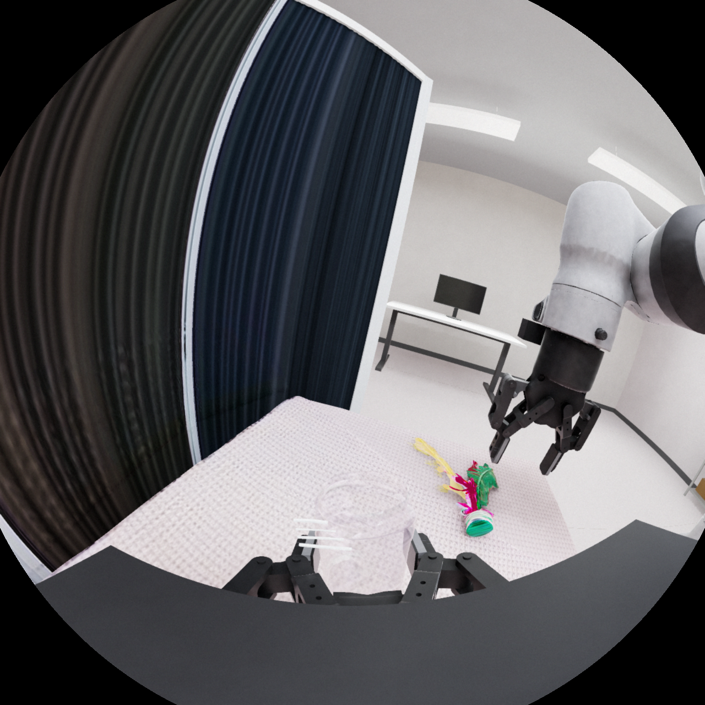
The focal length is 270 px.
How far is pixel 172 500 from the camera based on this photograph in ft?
0.858

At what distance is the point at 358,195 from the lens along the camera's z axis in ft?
1.948

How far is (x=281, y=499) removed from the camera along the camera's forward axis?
32.7 centimetres

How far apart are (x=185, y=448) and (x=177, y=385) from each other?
6.51 inches

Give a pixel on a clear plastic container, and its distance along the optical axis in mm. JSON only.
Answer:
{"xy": [357, 559], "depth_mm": 119}

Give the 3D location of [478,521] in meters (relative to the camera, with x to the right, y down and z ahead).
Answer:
(0.173, 0.232, 0.296)

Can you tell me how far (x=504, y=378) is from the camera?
10.22 inches

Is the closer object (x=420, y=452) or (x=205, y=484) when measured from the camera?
(x=205, y=484)

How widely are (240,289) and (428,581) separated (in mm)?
550

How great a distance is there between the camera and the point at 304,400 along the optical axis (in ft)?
2.002

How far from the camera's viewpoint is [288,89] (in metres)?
0.372

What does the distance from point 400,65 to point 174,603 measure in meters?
1.002

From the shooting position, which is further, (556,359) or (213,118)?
(213,118)

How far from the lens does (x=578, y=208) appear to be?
176 millimetres

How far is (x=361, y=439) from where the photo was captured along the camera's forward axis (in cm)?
51.0

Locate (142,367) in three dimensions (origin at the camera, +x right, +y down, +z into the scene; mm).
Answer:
(-335, 24, 344)

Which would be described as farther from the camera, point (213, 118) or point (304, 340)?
point (304, 340)

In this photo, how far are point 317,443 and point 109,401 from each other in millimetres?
356
